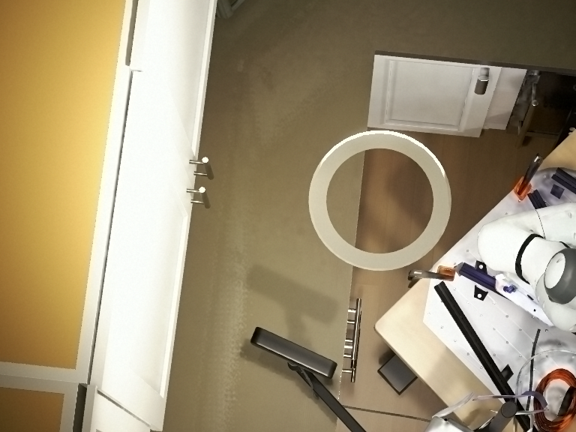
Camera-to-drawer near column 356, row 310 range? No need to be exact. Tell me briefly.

Its depth is about 14 feet.

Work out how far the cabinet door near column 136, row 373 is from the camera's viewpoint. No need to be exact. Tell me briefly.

Its depth is about 10 feet.

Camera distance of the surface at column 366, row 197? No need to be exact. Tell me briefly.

About 17 feet from the camera.

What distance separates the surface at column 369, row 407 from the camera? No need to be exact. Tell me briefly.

The depth is 16 feet.

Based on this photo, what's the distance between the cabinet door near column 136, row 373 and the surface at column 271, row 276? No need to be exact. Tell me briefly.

approx 3 feet

